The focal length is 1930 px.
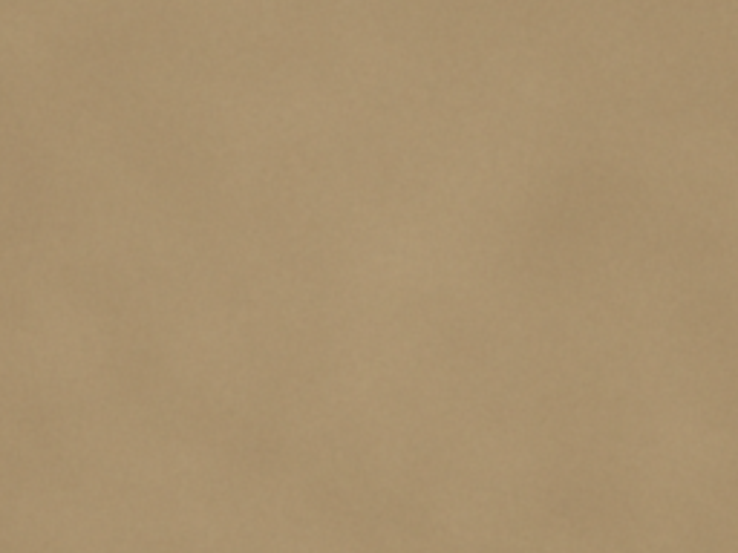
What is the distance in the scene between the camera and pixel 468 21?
0.212 m

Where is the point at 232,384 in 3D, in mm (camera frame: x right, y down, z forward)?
(-18, 14, 246)

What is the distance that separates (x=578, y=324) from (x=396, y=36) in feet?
0.126

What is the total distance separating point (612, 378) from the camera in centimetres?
22.1

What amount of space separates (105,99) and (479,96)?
0.050 metres

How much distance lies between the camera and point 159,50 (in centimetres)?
23.2

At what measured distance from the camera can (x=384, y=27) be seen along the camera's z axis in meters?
0.217

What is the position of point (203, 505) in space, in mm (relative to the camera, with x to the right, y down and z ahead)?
(-22, 31, 256)

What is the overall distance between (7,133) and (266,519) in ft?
0.197

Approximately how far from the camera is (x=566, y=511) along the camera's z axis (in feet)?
0.757

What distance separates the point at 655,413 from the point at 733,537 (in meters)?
0.017

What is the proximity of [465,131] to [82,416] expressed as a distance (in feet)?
0.243

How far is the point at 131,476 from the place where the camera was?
260 millimetres

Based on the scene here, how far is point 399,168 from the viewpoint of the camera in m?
0.223

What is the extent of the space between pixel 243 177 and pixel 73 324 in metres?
0.037

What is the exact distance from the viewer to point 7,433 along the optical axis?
0.877ft

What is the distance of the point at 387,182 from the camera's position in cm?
22.4

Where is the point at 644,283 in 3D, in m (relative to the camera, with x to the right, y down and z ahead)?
(0.031, 0.001, 0.215)
